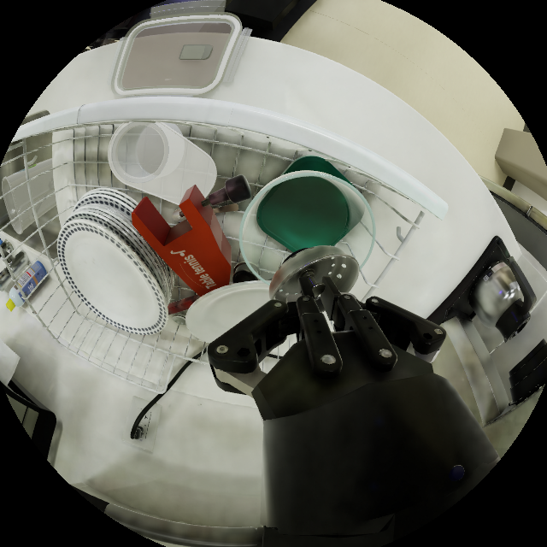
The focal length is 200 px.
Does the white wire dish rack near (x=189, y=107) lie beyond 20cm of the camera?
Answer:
No.
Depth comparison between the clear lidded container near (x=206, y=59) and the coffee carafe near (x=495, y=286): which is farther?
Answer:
coffee carafe
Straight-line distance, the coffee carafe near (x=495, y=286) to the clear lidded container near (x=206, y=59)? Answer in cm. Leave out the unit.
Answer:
67.2
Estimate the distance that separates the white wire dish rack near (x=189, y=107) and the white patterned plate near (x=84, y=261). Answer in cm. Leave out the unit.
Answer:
33.5
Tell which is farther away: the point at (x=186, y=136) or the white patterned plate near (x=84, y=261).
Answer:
white patterned plate near (x=84, y=261)
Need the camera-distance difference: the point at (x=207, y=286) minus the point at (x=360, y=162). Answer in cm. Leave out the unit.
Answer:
18.2
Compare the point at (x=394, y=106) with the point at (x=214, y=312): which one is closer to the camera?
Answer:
point at (x=394, y=106)
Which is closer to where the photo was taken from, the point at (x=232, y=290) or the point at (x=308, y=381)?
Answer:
point at (x=308, y=381)
